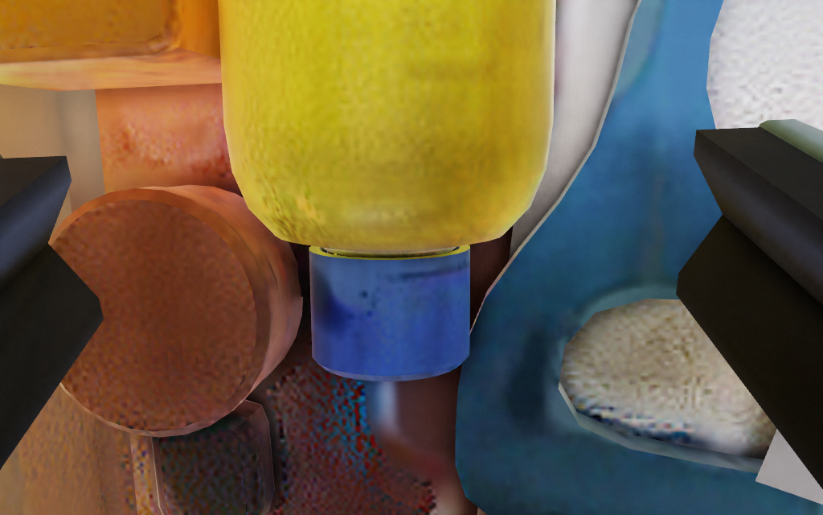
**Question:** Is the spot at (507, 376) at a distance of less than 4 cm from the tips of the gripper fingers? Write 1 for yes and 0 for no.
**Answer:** 0

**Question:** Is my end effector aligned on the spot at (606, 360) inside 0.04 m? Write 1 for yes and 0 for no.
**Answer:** 0

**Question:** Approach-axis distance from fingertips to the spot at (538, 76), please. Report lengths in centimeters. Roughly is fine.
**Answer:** 2 cm

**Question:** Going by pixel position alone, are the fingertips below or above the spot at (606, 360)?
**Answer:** Above

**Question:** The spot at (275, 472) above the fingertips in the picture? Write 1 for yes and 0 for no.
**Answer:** 0

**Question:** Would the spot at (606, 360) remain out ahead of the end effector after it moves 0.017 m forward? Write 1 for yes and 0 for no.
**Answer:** 1

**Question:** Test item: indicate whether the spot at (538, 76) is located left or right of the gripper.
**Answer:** Right

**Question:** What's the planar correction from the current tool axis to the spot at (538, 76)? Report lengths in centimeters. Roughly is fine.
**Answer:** Right 2 cm / up 1 cm

